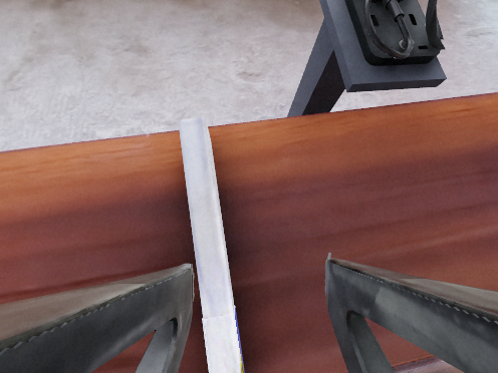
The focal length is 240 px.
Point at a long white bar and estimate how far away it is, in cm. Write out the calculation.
Position in the image: (216, 305)
Edges: (195, 248), (225, 244)
Span in pixels = √((225 - 195)² + (248 - 244)²) = 30 px
Physical span ≈ 1.7 cm
Distance = focal length × physical span / span in pixels = 240 × 1.7 / 30 = 13.6 cm
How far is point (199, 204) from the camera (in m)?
0.134
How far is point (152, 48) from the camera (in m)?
1.298
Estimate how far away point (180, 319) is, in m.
0.063
